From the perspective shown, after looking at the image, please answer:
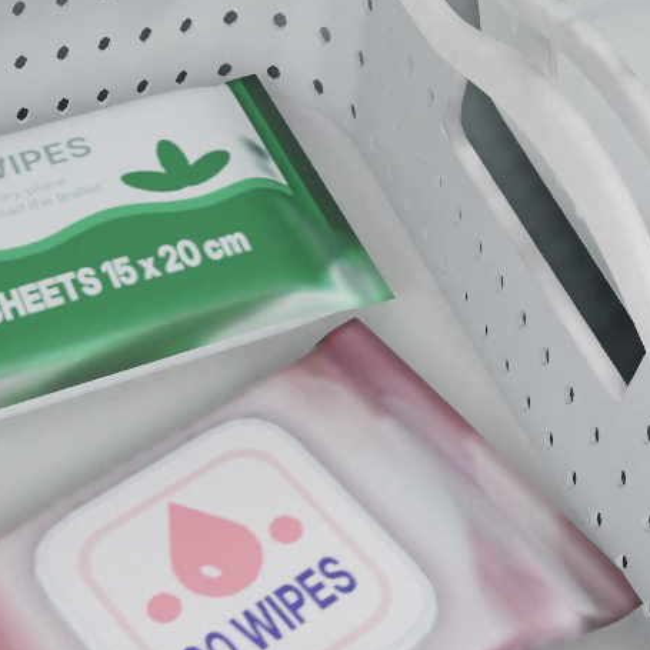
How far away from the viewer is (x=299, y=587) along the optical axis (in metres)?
0.38

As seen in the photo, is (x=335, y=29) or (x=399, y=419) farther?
(x=335, y=29)

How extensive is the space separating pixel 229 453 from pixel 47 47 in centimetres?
14.1

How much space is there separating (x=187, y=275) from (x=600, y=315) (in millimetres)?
110

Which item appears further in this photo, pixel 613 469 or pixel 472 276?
pixel 472 276

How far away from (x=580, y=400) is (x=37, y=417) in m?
0.13

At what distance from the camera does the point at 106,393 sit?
0.44 meters

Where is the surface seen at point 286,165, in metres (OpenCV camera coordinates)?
(-0.010, -0.043, 0.481)

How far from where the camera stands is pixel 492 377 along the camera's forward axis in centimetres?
44.6

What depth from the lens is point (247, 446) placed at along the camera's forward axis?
0.40m

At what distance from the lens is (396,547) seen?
38.5 cm

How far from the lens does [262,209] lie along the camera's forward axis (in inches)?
17.96

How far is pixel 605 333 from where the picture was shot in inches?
18.41

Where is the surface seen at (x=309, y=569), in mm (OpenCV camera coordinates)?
(-3, 51, 381)

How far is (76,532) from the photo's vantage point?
38.4cm

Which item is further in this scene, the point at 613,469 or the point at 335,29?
the point at 335,29

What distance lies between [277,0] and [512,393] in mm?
132
